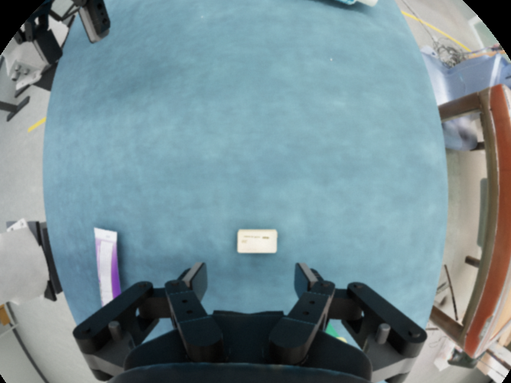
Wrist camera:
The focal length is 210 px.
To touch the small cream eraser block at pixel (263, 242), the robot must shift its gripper 1 centimeter right, 1 centimeter up and 8 centimeters forward.
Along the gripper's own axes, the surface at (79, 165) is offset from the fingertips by 26 centimeters left, 11 centimeters up and 9 centimeters forward.
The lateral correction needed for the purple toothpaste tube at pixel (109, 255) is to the left.
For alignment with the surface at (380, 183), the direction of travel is right.
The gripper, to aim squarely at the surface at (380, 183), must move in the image up.
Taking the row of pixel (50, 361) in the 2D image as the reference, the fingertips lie above it.
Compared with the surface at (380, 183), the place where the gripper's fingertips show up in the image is lower.
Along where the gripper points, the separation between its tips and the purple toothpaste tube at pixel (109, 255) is 7 centimeters.
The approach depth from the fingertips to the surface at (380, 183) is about 9 centimeters.
